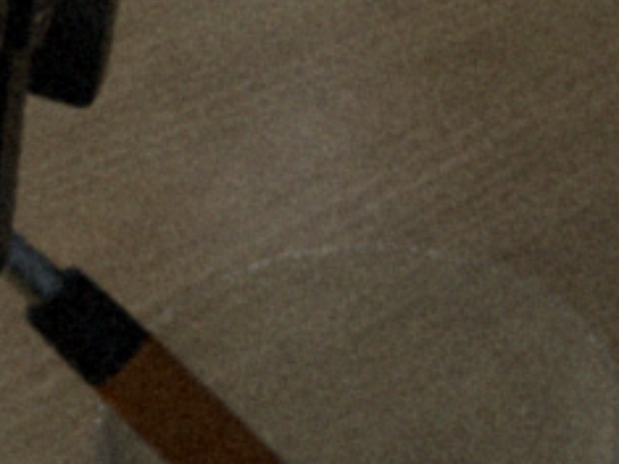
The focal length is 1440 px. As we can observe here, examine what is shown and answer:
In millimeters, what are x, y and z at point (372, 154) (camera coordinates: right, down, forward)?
(19, -24, 437)

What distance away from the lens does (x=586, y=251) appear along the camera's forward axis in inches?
15.40

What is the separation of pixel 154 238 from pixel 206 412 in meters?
0.198

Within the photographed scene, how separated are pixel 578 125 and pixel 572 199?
0.127ft

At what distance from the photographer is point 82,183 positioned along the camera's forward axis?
43.6 centimetres

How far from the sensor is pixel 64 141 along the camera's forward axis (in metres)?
0.456

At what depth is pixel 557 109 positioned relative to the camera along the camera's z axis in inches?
17.69

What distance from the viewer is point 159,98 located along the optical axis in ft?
1.552

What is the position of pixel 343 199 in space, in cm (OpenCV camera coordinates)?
(1.0, -1.0, 41.9)

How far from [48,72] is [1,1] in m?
0.078

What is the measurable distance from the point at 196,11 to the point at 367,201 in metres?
0.138

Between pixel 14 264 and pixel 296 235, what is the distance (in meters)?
0.206

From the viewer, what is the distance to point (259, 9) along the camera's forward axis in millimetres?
518

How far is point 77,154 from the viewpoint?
45.0 cm

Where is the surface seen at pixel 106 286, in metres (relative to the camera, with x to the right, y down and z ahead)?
(-0.056, 0.015, 0.394)

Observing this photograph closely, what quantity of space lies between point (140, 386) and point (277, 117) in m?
0.254

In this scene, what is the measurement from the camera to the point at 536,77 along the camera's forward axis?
1.526 ft

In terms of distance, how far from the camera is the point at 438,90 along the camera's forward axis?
463 millimetres
